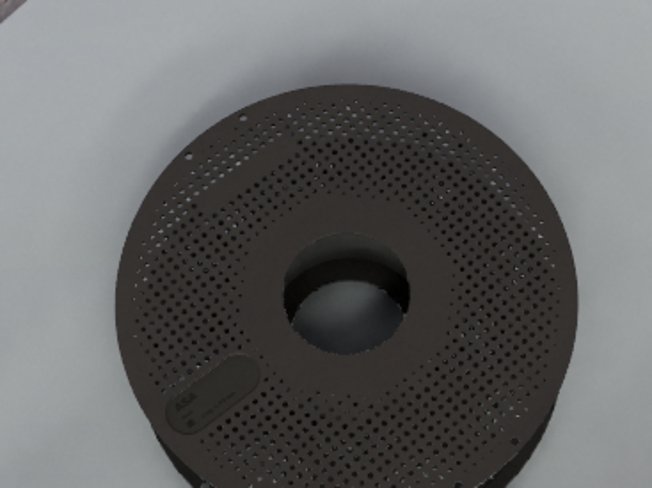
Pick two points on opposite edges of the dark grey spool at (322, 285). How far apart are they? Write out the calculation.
Real size ≈ 20.0 cm
Edge pixels: (115, 285), (576, 285)
Apparent size = 576 - 115 = 461 px
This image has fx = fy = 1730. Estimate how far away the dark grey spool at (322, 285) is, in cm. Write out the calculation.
Depth = focal length * real size / apparent size = 1730 * 20.0 / 461 = 75.1 cm
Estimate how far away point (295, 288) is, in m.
0.82
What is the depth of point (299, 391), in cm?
73.5
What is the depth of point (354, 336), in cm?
81.4
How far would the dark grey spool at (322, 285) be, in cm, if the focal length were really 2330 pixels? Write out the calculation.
Depth = focal length * real size / apparent size = 2330 * 20.0 / 461 = 101.1 cm
